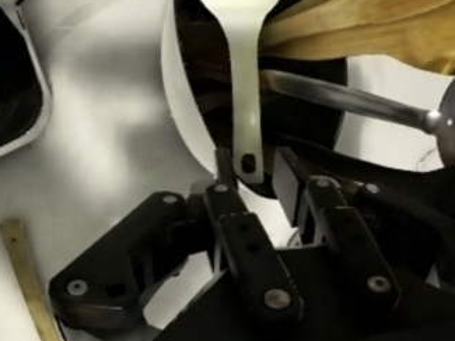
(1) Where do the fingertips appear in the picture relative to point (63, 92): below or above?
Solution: below
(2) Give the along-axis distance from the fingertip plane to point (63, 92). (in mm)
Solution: about 195 mm
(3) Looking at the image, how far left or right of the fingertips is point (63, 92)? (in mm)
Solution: left by 152 mm
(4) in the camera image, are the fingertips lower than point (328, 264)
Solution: no
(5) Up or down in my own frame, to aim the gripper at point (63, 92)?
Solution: down
